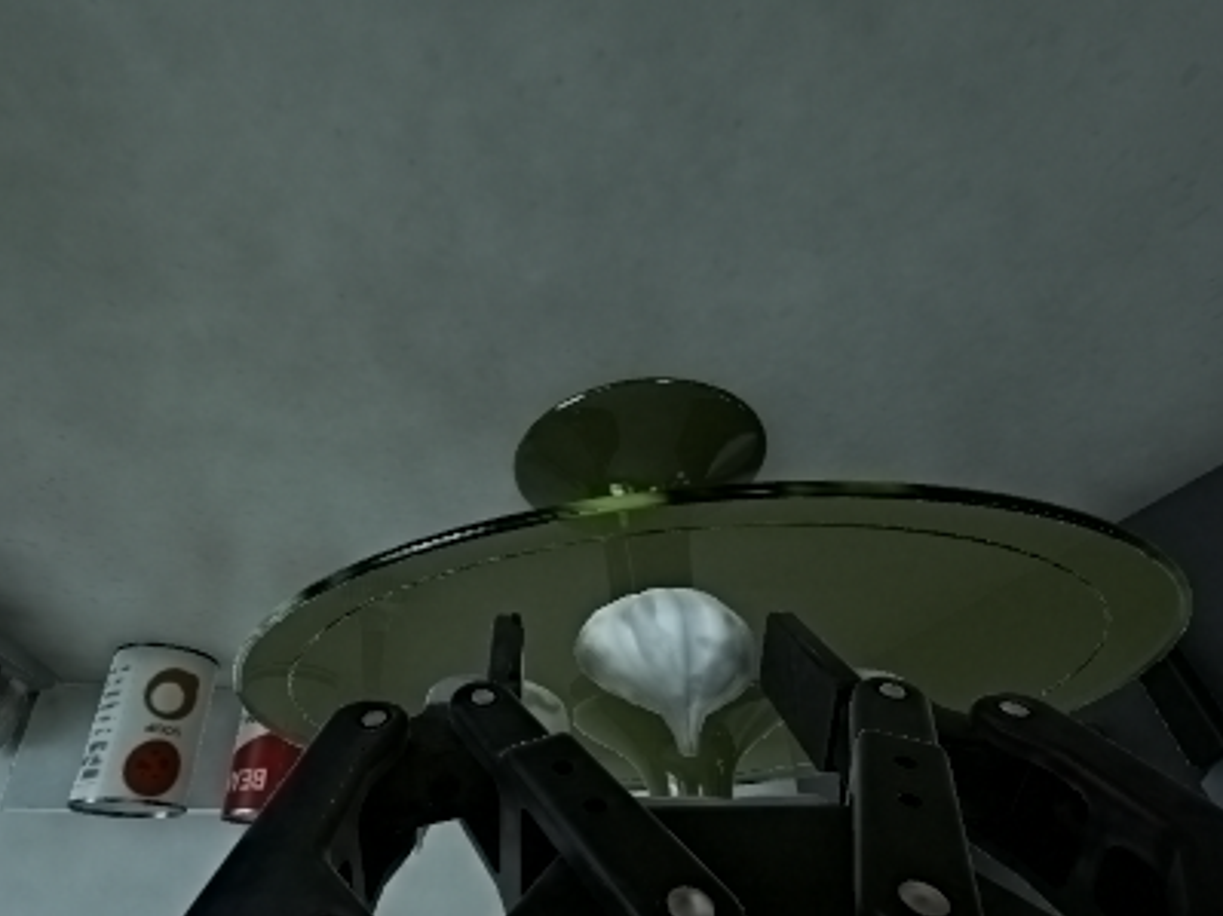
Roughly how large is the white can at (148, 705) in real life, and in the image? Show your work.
True span ~ 13.0 cm
Edge pixels: (123, 817), (163, 643)
Span in the image = sqrt((163 - 123)**2 + (817 - 643)**2) = 179 px
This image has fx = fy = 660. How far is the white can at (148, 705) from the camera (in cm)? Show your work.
Depth = focal length * true span / span in the image = 660 * 13.0 / 179 = 47.9 cm
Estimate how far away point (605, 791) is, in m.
0.088
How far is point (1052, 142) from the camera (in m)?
0.182
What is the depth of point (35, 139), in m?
0.176
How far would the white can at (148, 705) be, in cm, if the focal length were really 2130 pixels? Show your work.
Depth = focal length * true span / span in the image = 2130 * 13.0 / 179 = 154.7 cm
